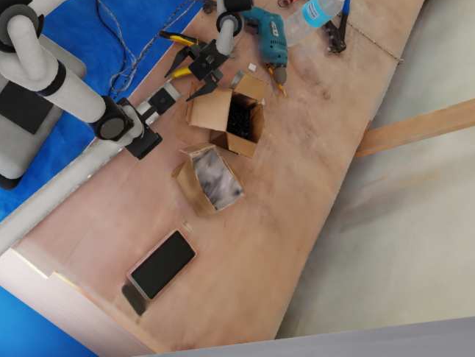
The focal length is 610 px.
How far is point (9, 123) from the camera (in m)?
1.81
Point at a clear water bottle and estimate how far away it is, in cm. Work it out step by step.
Location: (321, 4)
Edges: (303, 5), (319, 27)
Size in pixels = √((319 − 303)² + (27 − 5)²) = 27 px
Physical size ≈ 7.4 cm
Depth = focal length × physical size / size in pixels = 610 × 7.4 / 27 = 167.2 cm
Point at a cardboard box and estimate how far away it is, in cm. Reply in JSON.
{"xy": [184, 179], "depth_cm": 141.1}
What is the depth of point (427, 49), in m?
2.35
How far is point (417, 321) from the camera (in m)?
1.53
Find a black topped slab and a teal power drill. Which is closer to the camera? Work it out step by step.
Black topped slab: at (162, 256), depth ≈ 133.8 cm
Teal power drill: at (266, 43), depth ≈ 166.7 cm
Depths: 133.8 < 166.7
Answer: black topped slab
